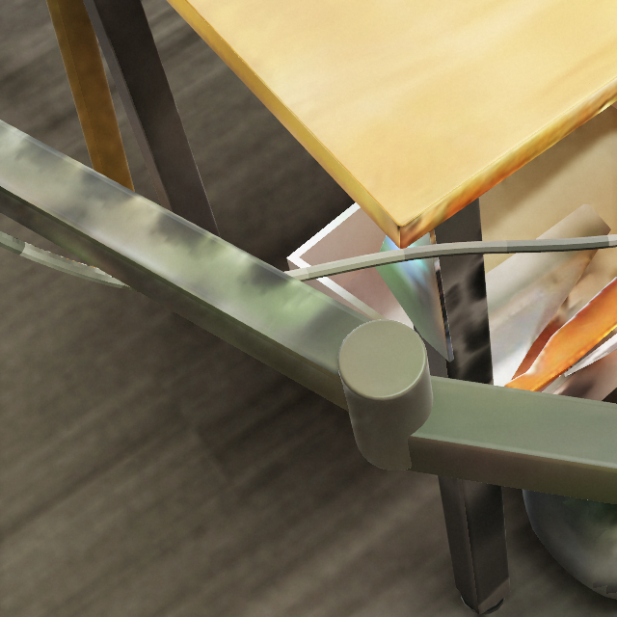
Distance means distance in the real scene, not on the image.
distance from pixel <110, 469> to pixel <8, 332> is roughly 0.22 meters
As for pixel <83, 115> and pixel <332, 18>, the farther away is pixel <83, 115>.
As for pixel <415, 166> and pixel <338, 464>, the farther away is pixel <338, 464>.
Along the camera's viewing axis, pixel <8, 332> is 1.79 meters out.
